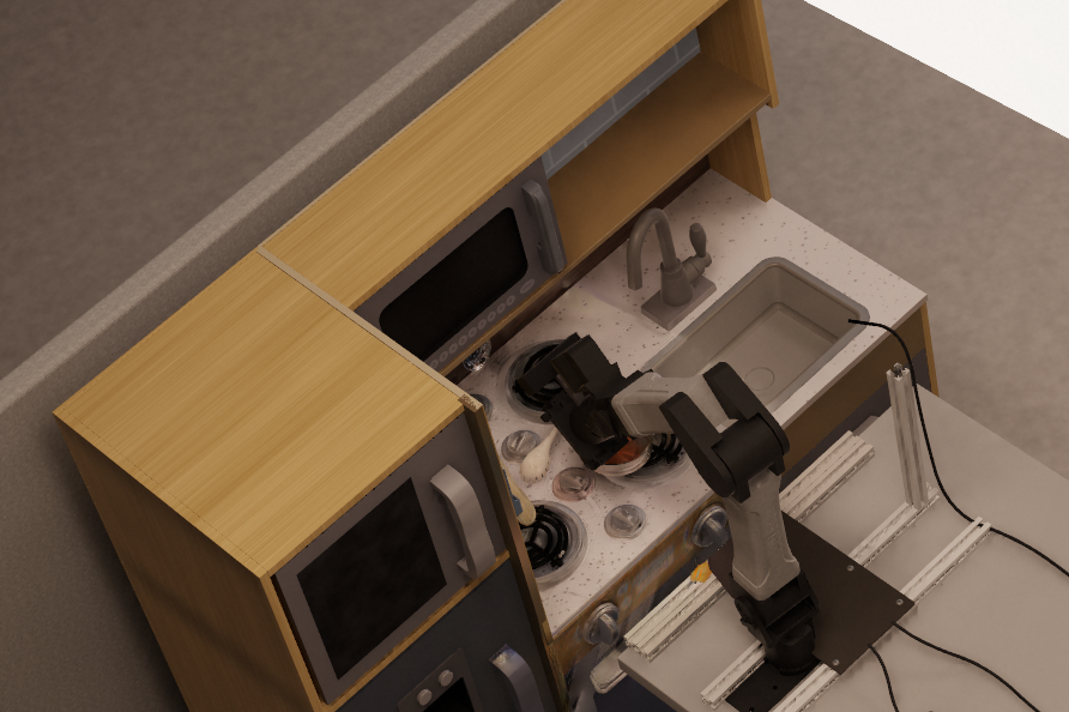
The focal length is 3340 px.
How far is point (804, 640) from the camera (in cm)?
392.7
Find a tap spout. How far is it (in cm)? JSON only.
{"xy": [642, 229], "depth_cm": 420.0}
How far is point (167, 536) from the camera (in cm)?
379.8
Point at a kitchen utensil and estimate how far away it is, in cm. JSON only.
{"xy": [541, 462], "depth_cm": 421.7}
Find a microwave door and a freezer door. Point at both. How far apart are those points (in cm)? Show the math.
Microwave door: pixel (503, 258), depth ≈ 403.5 cm
Freezer door: pixel (447, 528), depth ≈ 382.9 cm
Gap across the image ≈ 32.2 cm
Depth gap = 403.5 − 382.9 = 20.6 cm
Total distance = √(gap across the image² + depth gap²) = √(32.2² + 20.6²) = 38.2 cm
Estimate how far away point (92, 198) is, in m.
5.538
